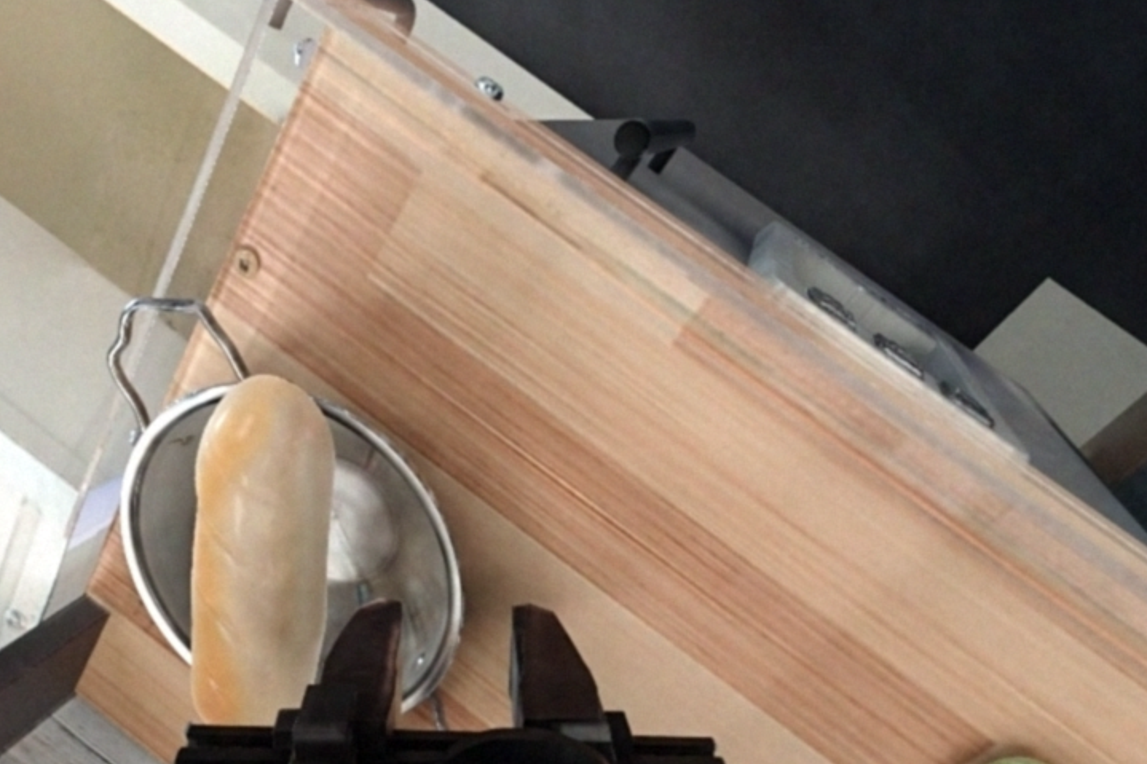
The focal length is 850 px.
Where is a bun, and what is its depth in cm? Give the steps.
Location: (265, 559)
Endpoints: (193, 548), (328, 553)
Span in pixels = sqrt((328 - 193)^2 + (553 - 548)^2) = 135 px
Real span: about 3.0 cm
Depth = focal length * real span / span in pixels = 850 * 3.0 / 135 = 18.9 cm
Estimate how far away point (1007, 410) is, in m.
0.451
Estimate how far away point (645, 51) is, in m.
0.631
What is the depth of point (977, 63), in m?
0.566
